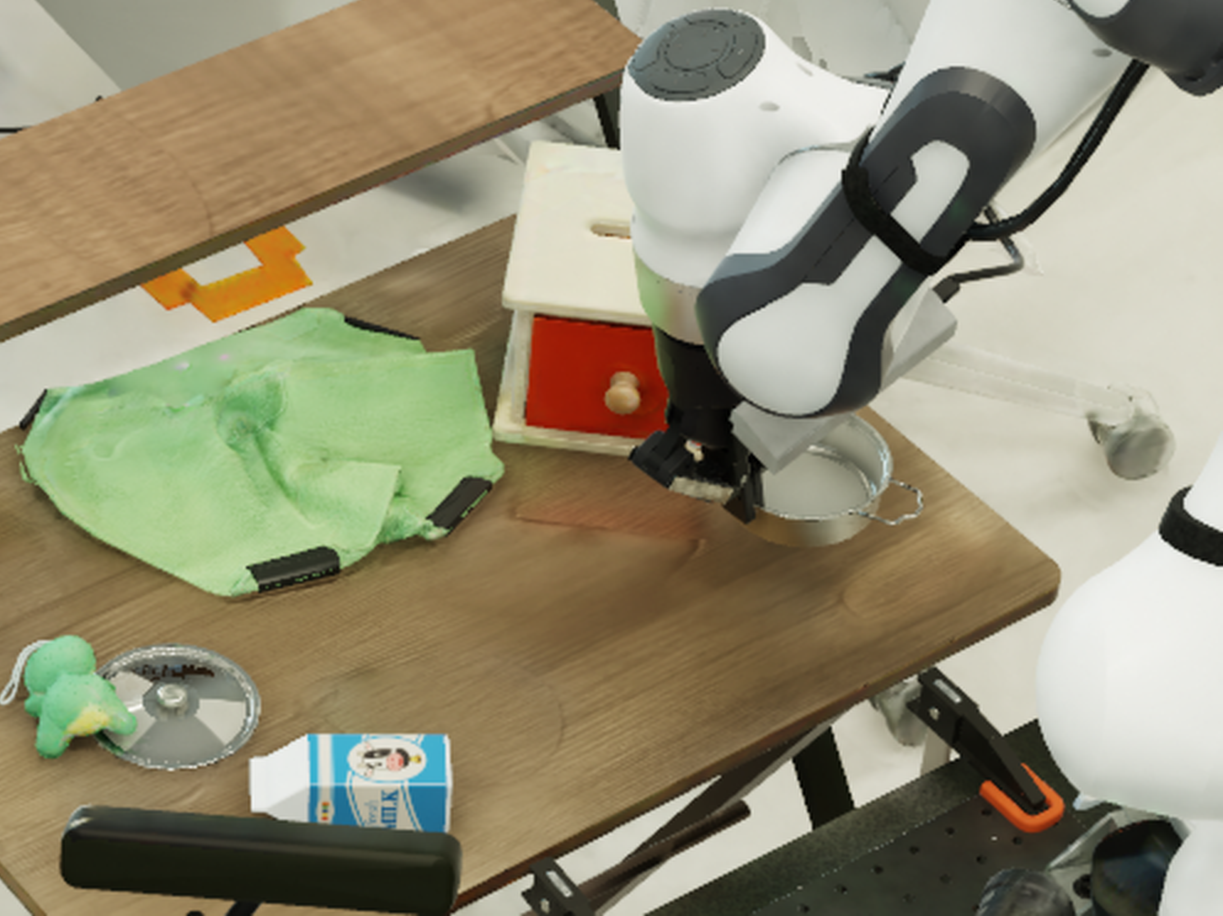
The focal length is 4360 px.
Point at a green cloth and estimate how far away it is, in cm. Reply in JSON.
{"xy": [232, 503], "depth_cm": 250.0}
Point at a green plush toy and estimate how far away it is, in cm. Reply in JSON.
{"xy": [62, 693], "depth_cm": 234.7}
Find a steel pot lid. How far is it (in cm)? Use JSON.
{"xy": [171, 685], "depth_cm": 238.4}
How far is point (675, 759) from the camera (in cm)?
238.1
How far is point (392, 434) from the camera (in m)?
2.56
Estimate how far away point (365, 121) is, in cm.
259.4
